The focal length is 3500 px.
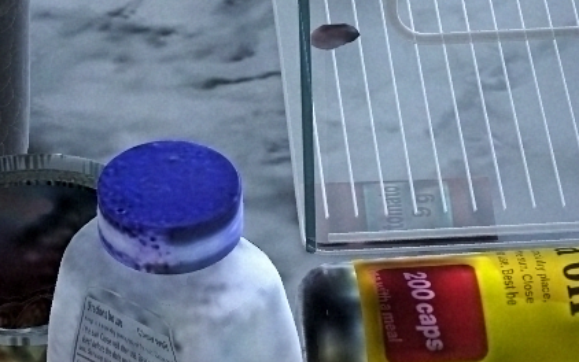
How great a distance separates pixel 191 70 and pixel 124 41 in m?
0.03

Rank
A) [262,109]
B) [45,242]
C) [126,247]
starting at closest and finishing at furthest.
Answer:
[126,247] < [45,242] < [262,109]

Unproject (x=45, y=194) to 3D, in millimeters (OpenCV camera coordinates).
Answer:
(-74, 4, 1063)

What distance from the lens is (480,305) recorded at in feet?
3.19

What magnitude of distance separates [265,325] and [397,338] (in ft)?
0.15

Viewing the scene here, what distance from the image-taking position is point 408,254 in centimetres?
111.5

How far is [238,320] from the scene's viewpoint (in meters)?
0.93

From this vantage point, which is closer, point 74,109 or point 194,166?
point 194,166

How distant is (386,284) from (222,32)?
0.25 meters

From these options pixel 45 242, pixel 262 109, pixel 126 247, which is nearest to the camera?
pixel 126 247

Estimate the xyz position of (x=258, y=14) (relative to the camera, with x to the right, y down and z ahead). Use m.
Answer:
(-0.011, -0.058, 1.220)

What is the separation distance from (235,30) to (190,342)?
0.30 metres

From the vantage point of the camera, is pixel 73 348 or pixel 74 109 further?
pixel 74 109

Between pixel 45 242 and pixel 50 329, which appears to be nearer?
pixel 50 329

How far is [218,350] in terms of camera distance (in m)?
0.93

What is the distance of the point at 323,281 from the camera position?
982mm

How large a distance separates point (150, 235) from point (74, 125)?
10.36 inches

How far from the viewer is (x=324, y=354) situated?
3.165ft

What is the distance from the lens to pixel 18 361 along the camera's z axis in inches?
39.13

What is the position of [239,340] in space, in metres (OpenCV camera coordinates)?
(-0.013, 0.042, 0.928)

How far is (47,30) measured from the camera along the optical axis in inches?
47.78

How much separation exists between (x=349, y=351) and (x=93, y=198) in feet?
0.42

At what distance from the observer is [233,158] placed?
3.791 feet
